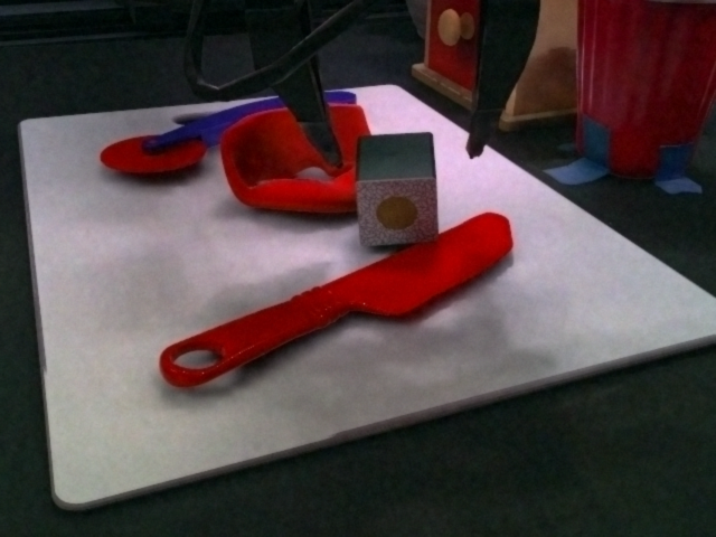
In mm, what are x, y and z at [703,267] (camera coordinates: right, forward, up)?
(166, 380, 0)

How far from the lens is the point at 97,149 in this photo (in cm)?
48.4

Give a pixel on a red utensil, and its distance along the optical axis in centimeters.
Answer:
(278,323), 30.5 centimeters

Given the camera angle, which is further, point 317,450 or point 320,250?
point 320,250

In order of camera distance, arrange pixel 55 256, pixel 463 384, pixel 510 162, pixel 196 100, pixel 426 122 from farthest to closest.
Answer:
pixel 196 100 > pixel 426 122 > pixel 510 162 > pixel 55 256 > pixel 463 384

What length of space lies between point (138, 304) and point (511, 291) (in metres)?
0.16

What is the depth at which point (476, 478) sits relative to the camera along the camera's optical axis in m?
0.26

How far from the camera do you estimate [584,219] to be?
41.1cm

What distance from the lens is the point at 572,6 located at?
518 mm

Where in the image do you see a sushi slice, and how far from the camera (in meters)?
[397, 199], 0.355 meters

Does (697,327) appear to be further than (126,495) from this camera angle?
Yes

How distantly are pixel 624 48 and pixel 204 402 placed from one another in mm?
297

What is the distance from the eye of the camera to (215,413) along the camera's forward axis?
27.5 cm

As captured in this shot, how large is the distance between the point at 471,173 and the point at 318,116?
0.15 metres

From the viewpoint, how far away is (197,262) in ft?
1.20

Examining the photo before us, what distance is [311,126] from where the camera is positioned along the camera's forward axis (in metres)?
0.34

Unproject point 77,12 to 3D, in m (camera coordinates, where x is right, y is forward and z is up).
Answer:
(-0.270, 0.760, 0.246)

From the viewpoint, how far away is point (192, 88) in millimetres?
238

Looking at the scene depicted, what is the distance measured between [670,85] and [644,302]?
0.488ft
